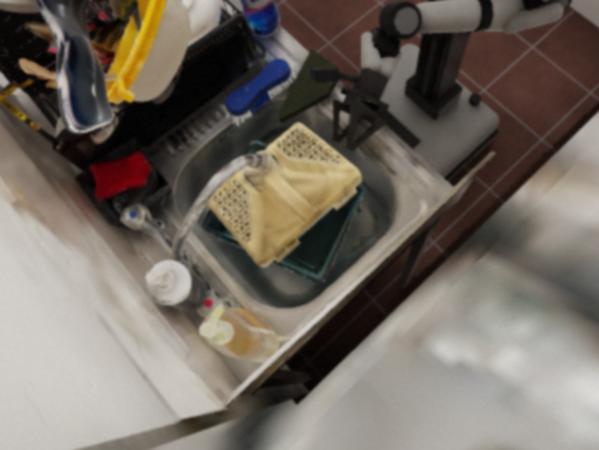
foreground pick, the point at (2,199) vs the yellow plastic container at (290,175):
the point at (2,199)
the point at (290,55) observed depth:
1.07 m
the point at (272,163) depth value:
0.96 m
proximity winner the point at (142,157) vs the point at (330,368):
the point at (142,157)
